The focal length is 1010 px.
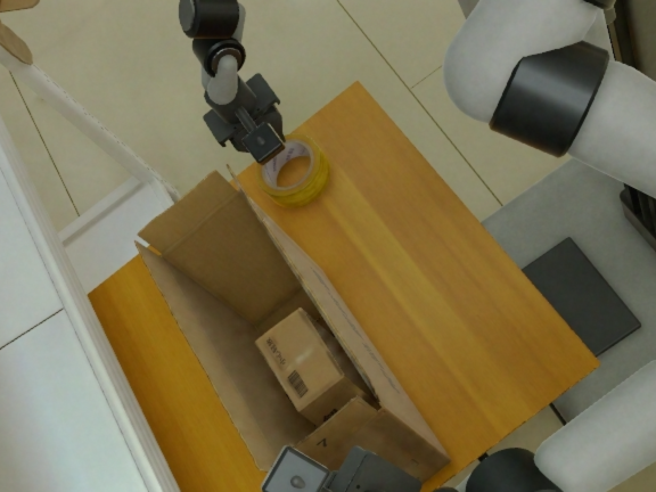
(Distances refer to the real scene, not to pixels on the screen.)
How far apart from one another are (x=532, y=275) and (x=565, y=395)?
0.700ft

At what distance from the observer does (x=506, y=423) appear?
1281 millimetres

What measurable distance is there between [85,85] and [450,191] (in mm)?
1435

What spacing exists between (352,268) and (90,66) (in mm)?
1418

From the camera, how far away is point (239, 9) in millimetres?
1276

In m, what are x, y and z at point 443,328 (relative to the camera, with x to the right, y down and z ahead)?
(0.156, 0.111, 1.363)

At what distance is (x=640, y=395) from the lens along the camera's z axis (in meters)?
0.727

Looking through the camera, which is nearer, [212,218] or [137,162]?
[212,218]

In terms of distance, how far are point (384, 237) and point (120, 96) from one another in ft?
4.220

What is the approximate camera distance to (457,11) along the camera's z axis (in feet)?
7.374

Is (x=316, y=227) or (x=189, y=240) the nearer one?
(x=189, y=240)

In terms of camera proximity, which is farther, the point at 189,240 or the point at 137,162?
the point at 137,162

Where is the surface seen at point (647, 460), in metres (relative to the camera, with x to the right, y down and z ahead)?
(0.229, 0.154, 0.727)

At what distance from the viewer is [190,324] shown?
1154 mm

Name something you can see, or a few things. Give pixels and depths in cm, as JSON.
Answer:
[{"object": "yellow packing tape roll", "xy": [294, 201], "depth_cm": 150.3}]

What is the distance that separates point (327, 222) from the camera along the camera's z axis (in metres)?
1.497

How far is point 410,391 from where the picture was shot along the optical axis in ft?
4.413

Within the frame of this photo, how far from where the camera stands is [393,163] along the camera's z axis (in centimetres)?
149.5
